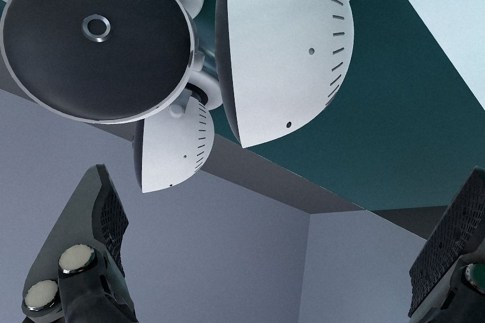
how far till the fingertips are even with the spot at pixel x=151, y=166 roughly 5.1in
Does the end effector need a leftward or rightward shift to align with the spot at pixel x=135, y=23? left
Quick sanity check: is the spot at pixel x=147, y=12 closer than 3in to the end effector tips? no
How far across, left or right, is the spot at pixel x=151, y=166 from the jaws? left: 5.4in
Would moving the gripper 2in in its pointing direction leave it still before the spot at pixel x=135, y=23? yes
